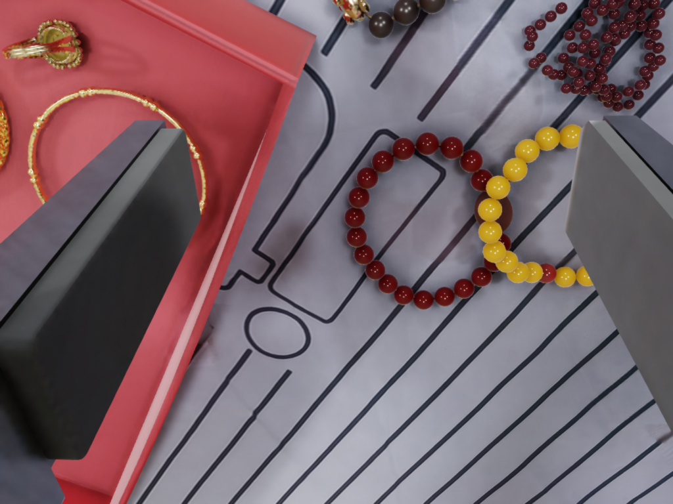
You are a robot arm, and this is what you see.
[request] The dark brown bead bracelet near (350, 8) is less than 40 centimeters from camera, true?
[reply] yep
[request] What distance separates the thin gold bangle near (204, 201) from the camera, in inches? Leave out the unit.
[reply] 7.8
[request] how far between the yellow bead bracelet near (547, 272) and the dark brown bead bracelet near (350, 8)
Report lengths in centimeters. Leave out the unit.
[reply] 11.4
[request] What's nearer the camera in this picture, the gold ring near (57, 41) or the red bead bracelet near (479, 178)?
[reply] gold ring
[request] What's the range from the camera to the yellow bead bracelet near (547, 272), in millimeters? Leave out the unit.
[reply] 207
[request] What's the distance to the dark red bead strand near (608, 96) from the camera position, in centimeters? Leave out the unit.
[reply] 17.3
